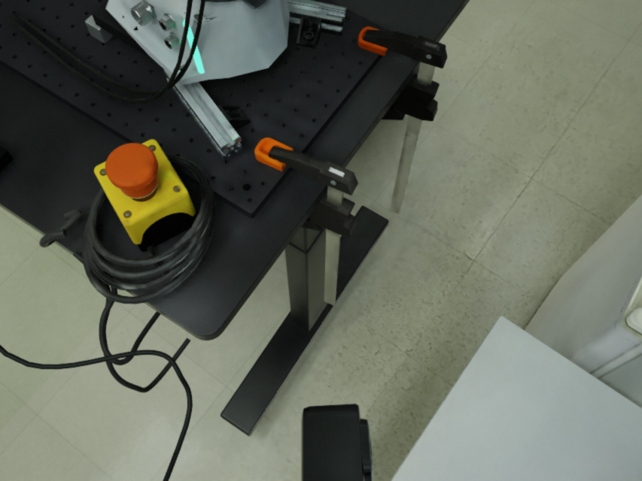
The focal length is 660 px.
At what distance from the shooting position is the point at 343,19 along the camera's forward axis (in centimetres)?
81.6

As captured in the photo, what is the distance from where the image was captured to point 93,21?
801mm

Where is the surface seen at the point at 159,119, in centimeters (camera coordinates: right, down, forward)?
(-18.9, -14.2, 77.5)

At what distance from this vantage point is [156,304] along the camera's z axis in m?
0.691

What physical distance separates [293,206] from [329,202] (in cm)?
5.7

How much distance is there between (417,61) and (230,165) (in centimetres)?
27.4

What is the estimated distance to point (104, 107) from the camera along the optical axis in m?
0.779

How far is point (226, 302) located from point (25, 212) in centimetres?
25.2

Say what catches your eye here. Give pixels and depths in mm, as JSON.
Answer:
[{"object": "yellow emergency stop box", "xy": [168, 213], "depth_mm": 674}]

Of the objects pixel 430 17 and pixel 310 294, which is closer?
pixel 430 17

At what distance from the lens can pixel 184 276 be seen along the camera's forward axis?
691 millimetres

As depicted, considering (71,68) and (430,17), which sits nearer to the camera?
(71,68)

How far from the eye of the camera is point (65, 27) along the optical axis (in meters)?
0.830

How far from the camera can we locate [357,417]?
374 mm

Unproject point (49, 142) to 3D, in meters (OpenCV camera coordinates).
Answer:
(-0.317, -0.115, 0.774)

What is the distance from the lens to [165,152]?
75.4 cm

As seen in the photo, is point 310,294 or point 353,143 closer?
point 353,143

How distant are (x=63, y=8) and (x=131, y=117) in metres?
0.197
